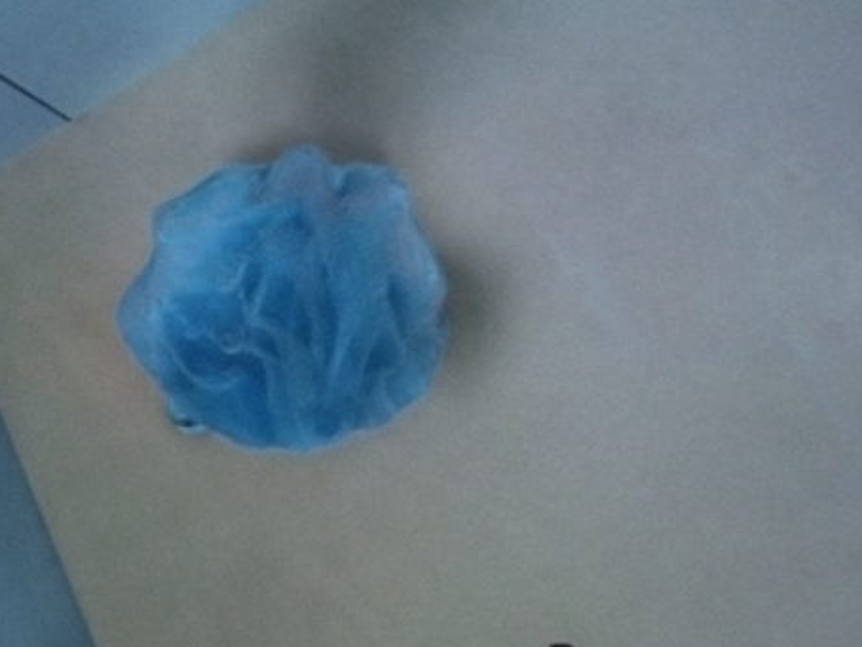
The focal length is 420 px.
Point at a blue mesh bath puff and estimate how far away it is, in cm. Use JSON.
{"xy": [253, 260], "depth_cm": 15.6}
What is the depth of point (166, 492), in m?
0.265
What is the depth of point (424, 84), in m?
0.256
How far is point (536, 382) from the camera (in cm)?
24.0
